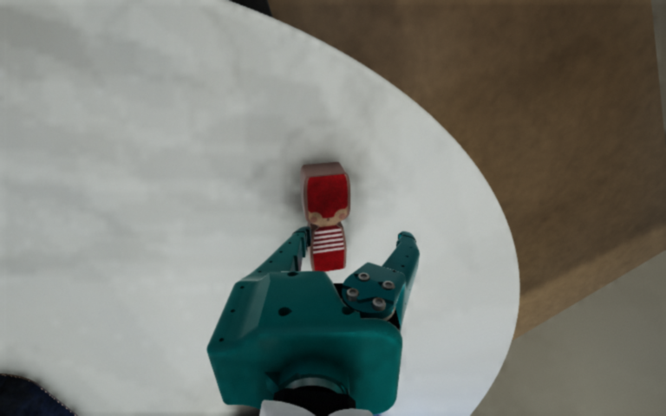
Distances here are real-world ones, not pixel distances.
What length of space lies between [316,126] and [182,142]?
0.07m

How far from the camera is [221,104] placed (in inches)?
6.35

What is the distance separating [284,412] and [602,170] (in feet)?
5.43

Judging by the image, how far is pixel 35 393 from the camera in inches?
8.63

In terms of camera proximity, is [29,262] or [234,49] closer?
[234,49]

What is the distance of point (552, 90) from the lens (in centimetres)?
102.7

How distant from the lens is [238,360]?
9.9 cm

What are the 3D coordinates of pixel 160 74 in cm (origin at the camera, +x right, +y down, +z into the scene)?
(-8.6, -6.7, 14.9)

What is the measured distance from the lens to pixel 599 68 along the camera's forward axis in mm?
1024

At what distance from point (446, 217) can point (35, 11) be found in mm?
256

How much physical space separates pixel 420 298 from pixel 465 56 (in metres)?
0.90

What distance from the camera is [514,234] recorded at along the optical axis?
52.22 inches

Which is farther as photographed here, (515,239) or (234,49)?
(515,239)

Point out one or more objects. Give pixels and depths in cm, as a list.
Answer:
- red striped block (328, 253): 20.0 cm

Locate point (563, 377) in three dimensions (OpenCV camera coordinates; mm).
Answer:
(1164, 857, 1513)

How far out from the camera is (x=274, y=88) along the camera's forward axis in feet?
0.54

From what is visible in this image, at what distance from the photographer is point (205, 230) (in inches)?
7.66

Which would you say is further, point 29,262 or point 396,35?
point 396,35
